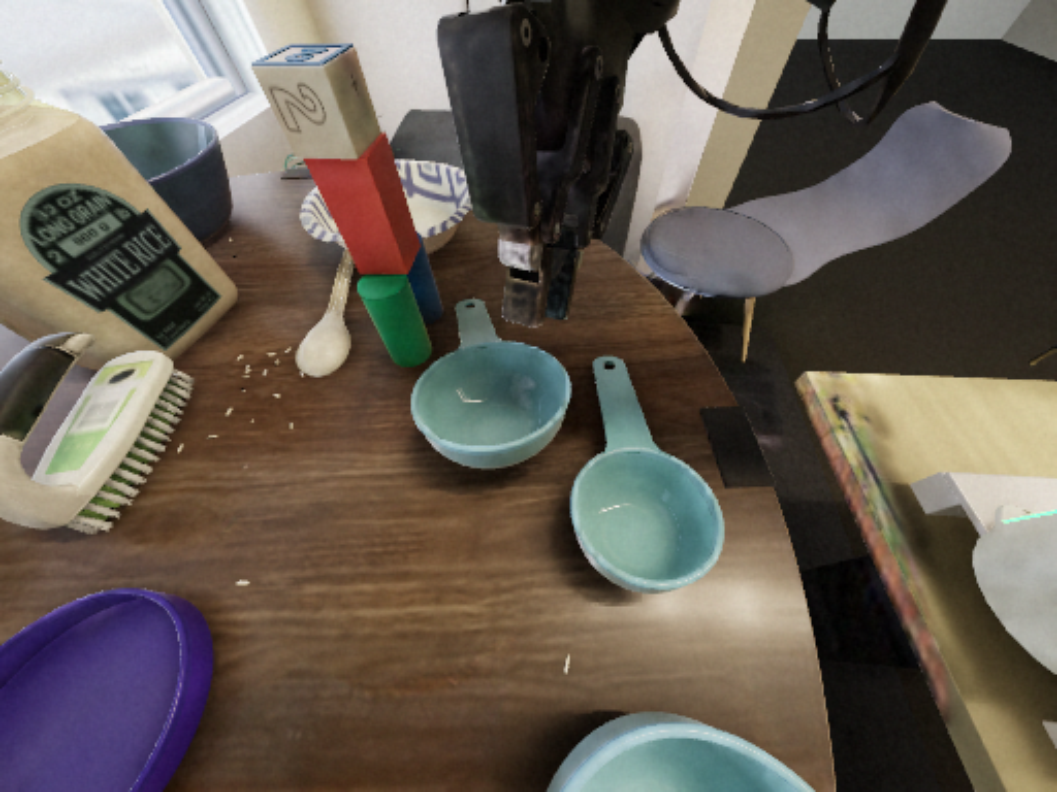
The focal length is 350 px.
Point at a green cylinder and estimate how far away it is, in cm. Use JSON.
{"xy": [387, 302], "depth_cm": 19.4}
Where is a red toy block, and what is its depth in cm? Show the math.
Pixel: (364, 199)
Edges: (334, 223), (406, 199)
Span in the image = √((406 − 334)² + (223 − 199)²) = 76 px
Physical span ≈ 3.9 cm
Distance = focal length × physical span / span in the image = 350 × 3.9 / 76 = 18.0 cm
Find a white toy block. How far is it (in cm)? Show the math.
Pixel: (331, 116)
Edges: (279, 123), (364, 80)
Span in the image = √((364 − 279)² + (123 − 80)²) = 95 px
Physical span ≈ 4.0 cm
Distance = focal length × physical span / span in the image = 350 × 4.0 / 95 = 14.7 cm
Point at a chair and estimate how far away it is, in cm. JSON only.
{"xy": [876, 190], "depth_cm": 122.6}
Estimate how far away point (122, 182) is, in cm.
20.2
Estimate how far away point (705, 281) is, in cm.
117.1
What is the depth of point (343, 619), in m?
0.157
